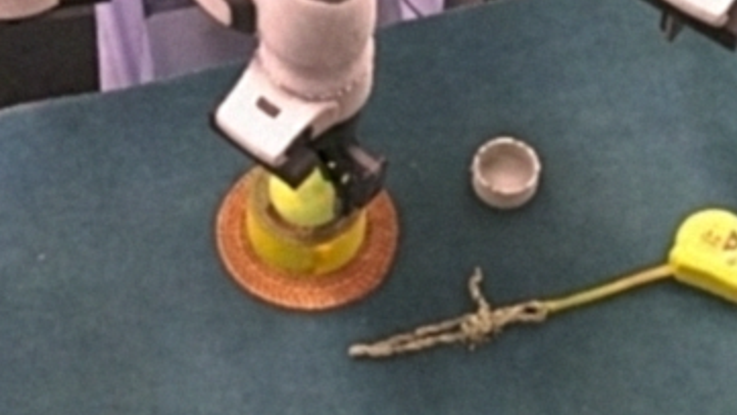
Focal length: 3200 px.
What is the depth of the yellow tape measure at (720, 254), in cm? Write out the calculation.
Actual size: about 6.8 cm
Edges: (707, 290), (735, 216)
Size in the image = sqrt((735 - 707)^2 + (290 - 216)^2) = 79 px
Distance from the camera = focal length * actual size / size in the image = 3200 * 6.8 / 79 = 275.4 cm
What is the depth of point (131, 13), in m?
3.195
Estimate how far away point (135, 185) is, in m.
2.792
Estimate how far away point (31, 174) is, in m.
2.802
